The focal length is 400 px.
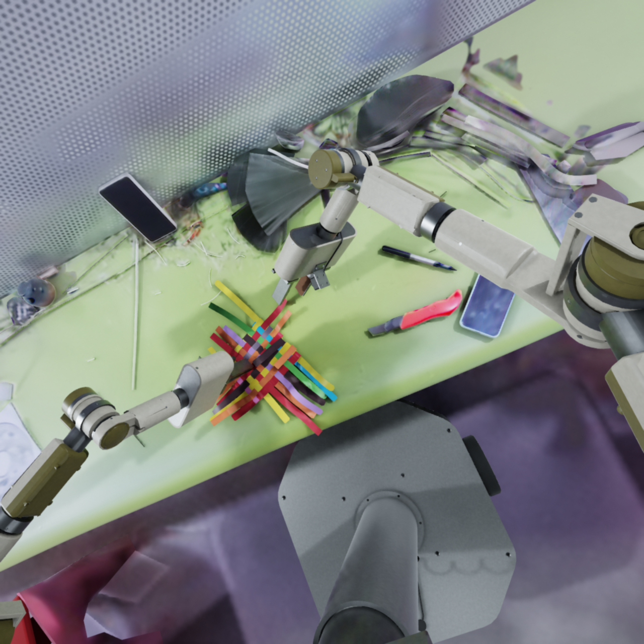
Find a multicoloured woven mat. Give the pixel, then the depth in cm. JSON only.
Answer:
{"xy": [273, 366], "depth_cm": 85.7}

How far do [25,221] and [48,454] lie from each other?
523 millimetres

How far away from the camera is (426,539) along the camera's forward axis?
1120mm

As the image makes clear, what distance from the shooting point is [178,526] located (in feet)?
5.44

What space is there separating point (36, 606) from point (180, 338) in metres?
1.07

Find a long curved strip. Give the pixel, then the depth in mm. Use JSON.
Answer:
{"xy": [449, 120], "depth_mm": 840}

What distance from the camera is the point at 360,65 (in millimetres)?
818

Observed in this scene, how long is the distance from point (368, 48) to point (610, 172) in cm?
52.1

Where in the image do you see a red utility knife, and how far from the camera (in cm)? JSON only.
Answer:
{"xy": [407, 318], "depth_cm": 79.5}

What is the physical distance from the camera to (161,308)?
94.0 centimetres

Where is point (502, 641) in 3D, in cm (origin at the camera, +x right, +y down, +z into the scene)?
(60.4, 106.8, 135.0)

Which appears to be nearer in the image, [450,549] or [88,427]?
[88,427]

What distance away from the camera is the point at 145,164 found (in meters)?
0.83

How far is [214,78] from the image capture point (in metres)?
0.71

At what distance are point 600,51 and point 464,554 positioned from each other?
121.5 cm

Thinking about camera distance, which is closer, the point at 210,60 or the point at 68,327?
the point at 210,60

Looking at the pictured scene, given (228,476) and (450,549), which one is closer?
(450,549)

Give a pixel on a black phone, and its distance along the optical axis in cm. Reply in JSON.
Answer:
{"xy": [112, 192], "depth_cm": 84.6}

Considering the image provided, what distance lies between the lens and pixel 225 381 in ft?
2.51

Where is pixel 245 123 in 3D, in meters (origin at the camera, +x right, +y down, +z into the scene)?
(-0.159, -0.412, 0.837)

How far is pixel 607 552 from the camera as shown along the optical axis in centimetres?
132.2
